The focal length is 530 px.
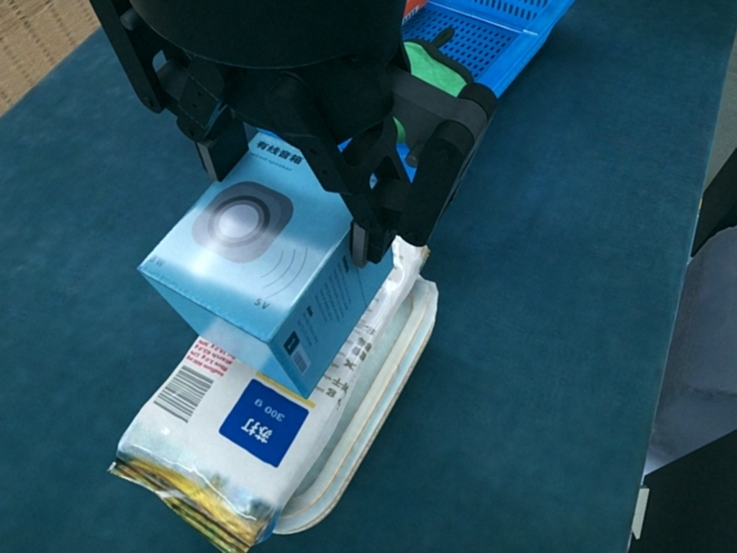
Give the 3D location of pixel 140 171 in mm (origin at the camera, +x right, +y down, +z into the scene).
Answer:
(-231, -107, 536)

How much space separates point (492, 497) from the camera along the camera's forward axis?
1.168ft

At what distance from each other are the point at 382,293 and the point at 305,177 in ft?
0.32

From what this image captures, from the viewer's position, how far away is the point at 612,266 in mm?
440

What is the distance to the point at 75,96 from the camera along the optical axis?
1.983 ft

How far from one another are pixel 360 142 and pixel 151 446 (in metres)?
0.20

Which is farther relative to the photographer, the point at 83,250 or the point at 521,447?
the point at 83,250

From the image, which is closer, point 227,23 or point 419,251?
point 227,23

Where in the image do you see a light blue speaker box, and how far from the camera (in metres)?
[220, 264], 0.216 metres

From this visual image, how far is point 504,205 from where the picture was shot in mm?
481

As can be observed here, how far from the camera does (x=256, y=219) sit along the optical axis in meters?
0.23

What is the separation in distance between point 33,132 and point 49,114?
2.9cm

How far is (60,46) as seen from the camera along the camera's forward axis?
3.940 feet

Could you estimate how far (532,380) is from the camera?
0.40m

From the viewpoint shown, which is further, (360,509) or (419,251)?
(360,509)

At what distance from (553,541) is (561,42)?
509 mm

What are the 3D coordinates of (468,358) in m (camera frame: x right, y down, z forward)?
(0.077, 0.064, 0.408)

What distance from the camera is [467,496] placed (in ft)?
1.17
